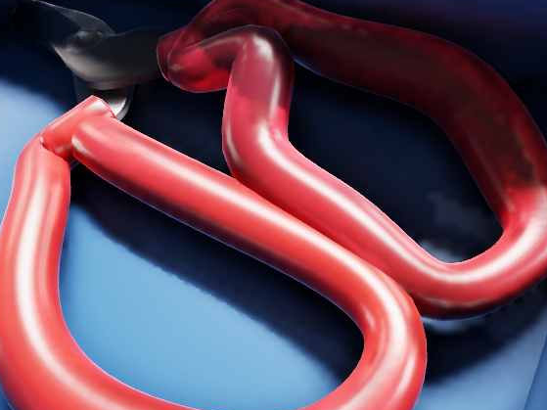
**Question:** So how far away from us is the spot at pixel (541,352) in this picture?
**Answer:** 8.8 cm

**Question:** So how far away from us is the red handled scissors at (512,149) in this picture?
**Answer:** 9.5 cm

**Question:** So how far away from us is the spot at pixel (515,354) in this picture?
**Answer:** 8.9 cm

**Question:** So how far away from us is the spot at pixel (541,209) in this picture?
**Answer:** 8.8 cm

**Question:** So how far away from us is the spot at pixel (142,46) in this picture?
**Answer:** 13.3 cm

**Question:** So how far away from us is the spot at pixel (271,138) in this picture?
**Answer:** 10.3 cm

